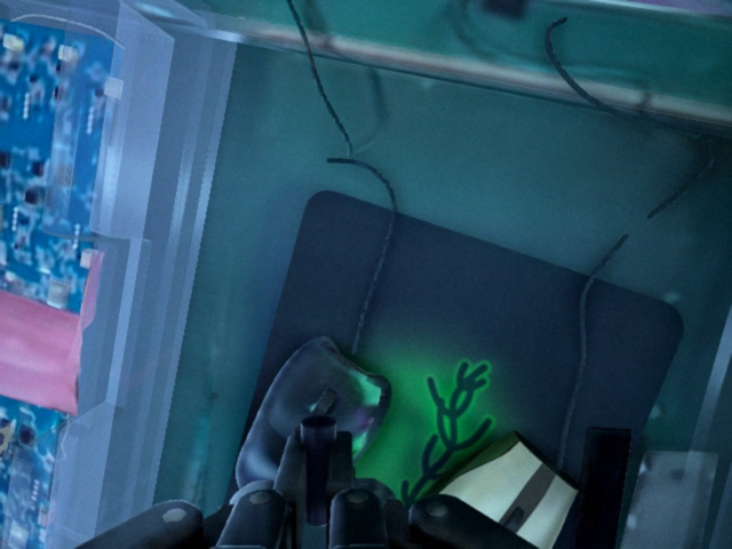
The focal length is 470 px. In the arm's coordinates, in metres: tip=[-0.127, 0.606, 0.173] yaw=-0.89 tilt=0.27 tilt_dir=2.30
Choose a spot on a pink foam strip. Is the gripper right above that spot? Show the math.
Pink foam strip: at (47, 335)
Going straight down, the gripper lands at: (386, 363)
Error right in the picture ≈ -0.173 m
Error up in the picture ≈ 0.019 m
Picture right, in the arm's axes = (cos(yaw), sin(yaw)) = (cos(-0.89), sin(-0.89)) = (0.629, -0.777)
Picture up, in the arm's axes = (-sin(yaw), cos(yaw)) = (0.777, 0.629)
Move = error right × picture right + error up × picture up = -0.173 × (0.629, -0.777) + 0.019 × (0.777, 0.629) = (-0.094, 0.146) m
Goal = tip + move = (-0.127, 0.606) + (-0.094, 0.146) = (-0.221, 0.752) m
Distance to move = √((-0.094)² + 0.146²) = 0.174 m
Lined up (within 0.02 m)? 0.174 ≥ 0.02, so no
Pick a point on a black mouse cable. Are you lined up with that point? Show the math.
Black mouse cable: at (381, 177)
Going straight down, the gripper lands at: (386, 363)
Error right in the picture ≈ -0.004 m
Error up in the picture ≈ 0.103 m
Picture right, in the arm's axes = (cos(yaw), sin(yaw)) = (cos(-0.89), sin(-0.89)) = (0.629, -0.777)
Picture up, in the arm's axes = (-sin(yaw), cos(yaw)) = (0.777, 0.629)
Move = error right × picture right + error up × picture up = -0.004 × (0.629, -0.777) + 0.103 × (0.777, 0.629) = (0.078, 0.068) m
Goal = tip + move = (-0.127, 0.606) + (0.078, 0.068) = (-0.049, 0.674) m
Distance to move = √(0.078² + 0.068²) = 0.103 m
Lined up (within 0.02 m)? 0.103 ≥ 0.02, so no
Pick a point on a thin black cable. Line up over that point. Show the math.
Thin black cable: at (573, 84)
Going straight down, the gripper lands at: (386, 363)
Error right in the picture ≈ 0.087 m
Error up in the picture ≈ 0.141 m
Picture right, in the arm's axes = (cos(yaw), sin(yaw)) = (cos(-0.89), sin(-0.89)) = (0.629, -0.777)
Picture up, in the arm's axes = (-sin(yaw), cos(yaw)) = (0.777, 0.629)
Move = error right × picture right + error up × picture up = 0.087 × (0.629, -0.777) + 0.141 × (0.777, 0.629) = (0.164, 0.021) m
Goal = tip + move = (-0.127, 0.606) + (0.164, 0.021) = (0.037, 0.627) m
Distance to move = √(0.164² + 0.021²) = 0.165 m
Lined up already (within 0.02 m)? 0.165 ≥ 0.02, so no
